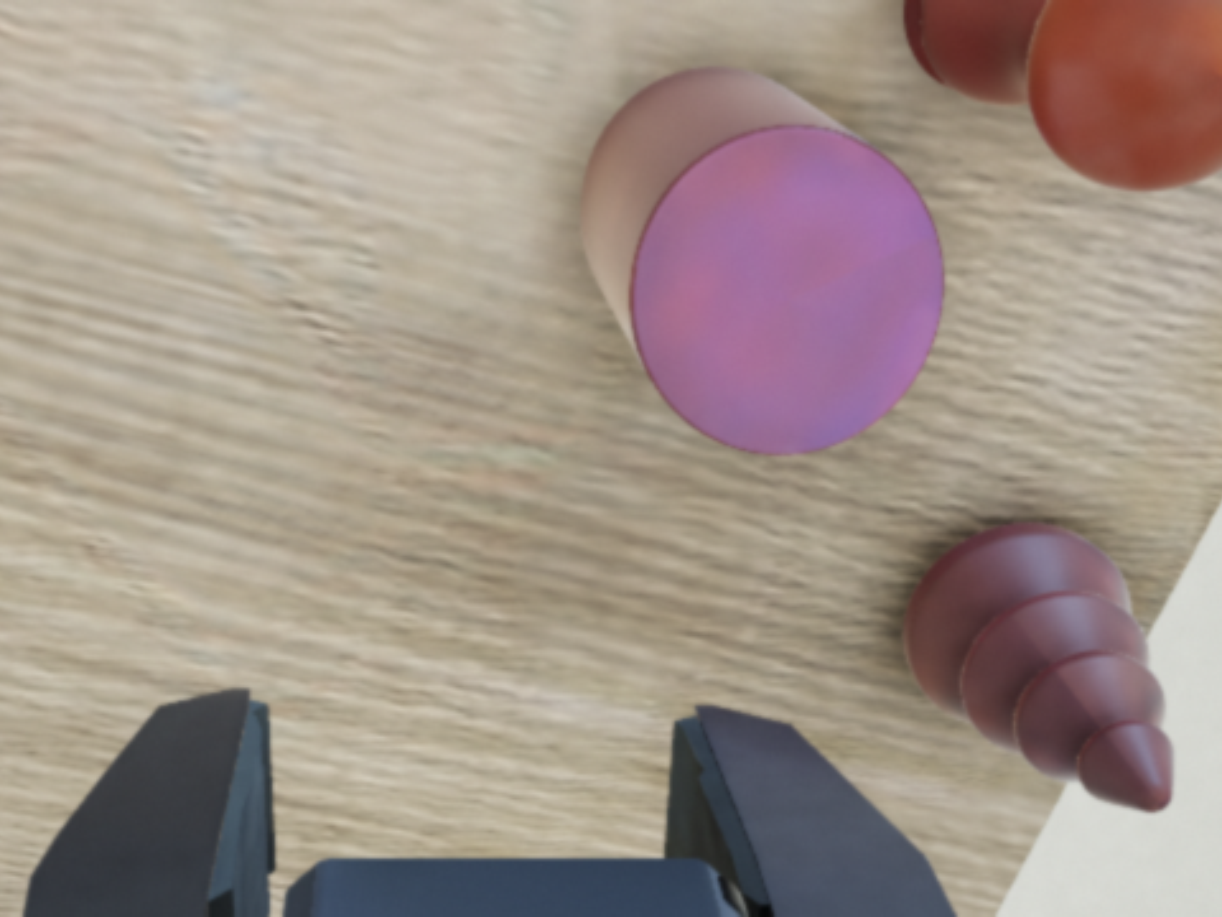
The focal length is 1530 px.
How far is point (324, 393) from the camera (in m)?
0.224
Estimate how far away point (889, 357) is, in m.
0.185
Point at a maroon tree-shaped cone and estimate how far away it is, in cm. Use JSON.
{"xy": [1055, 625], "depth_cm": 21.8}
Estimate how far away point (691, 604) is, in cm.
24.2
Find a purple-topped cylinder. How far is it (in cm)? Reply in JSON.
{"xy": [749, 317], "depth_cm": 18.1}
